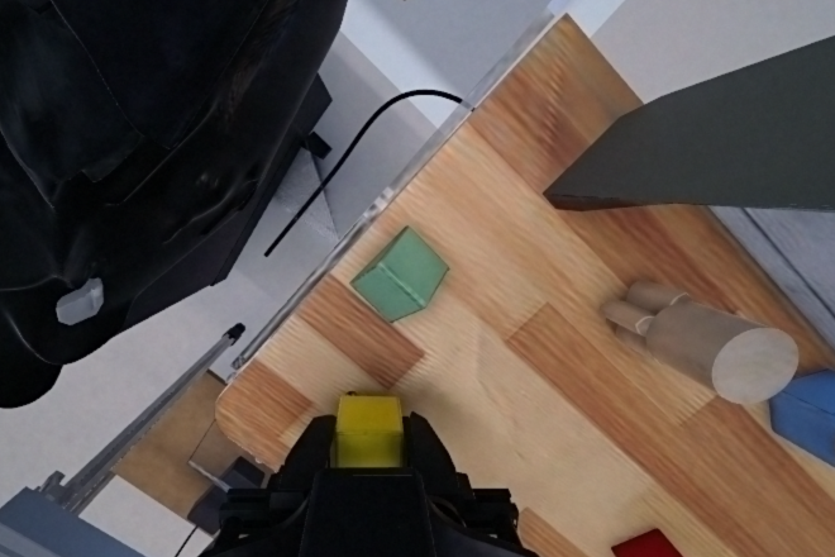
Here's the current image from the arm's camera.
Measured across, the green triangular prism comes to 4 centimeters.
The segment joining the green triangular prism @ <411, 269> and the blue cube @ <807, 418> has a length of 20 centimeters.
